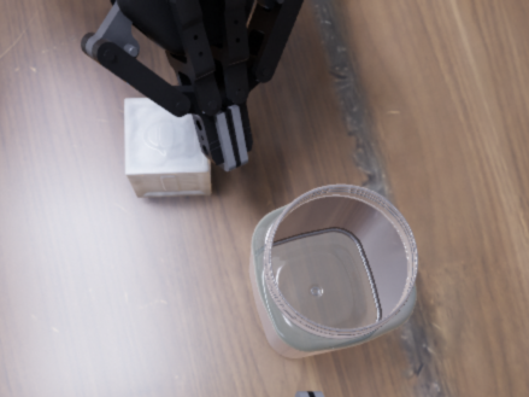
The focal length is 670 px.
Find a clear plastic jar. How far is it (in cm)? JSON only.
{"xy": [301, 278], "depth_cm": 46.8}
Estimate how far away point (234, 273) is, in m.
0.472
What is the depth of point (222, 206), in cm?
48.1
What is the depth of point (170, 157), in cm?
43.3
